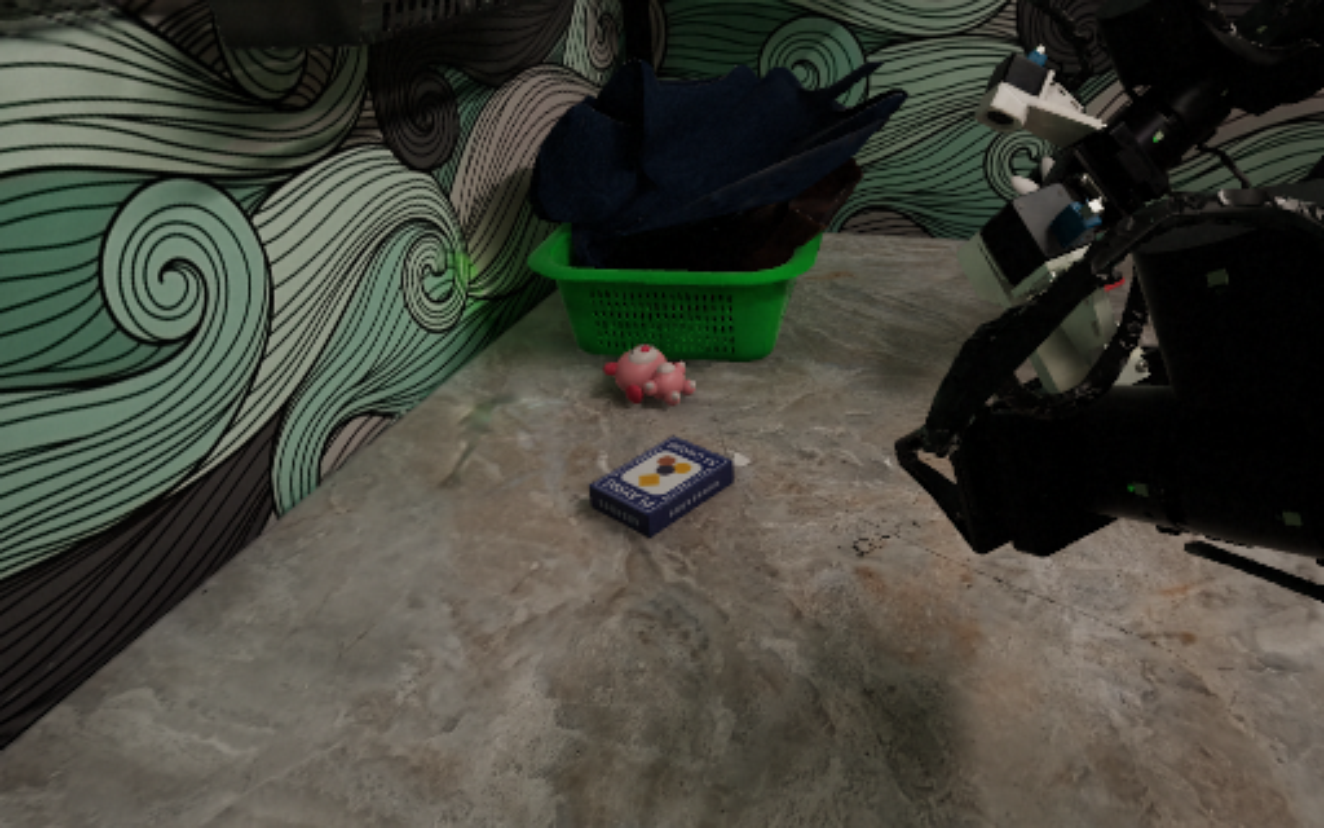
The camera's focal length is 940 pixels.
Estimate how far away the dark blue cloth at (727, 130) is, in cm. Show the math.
Actual size ≈ 30.4 cm
Edges: (530, 193), (842, 94)
Apparent size = √((842 - 530)² + (193 - 94)²) = 327 px
Depth = focal length × actual size / apparent size = 940 × 30.4 / 327 = 87.4 cm
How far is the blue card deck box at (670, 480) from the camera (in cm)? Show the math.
Actual size ≈ 9.6 cm
Edges: (609, 517), (718, 453)
Apparent size = √((718 - 609)² + (517 - 453)²) = 126 px
Depth = focal length × actual size / apparent size = 940 × 9.6 / 126 = 71.6 cm
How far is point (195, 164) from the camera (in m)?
0.642
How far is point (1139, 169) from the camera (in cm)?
67.1
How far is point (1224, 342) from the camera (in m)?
0.304
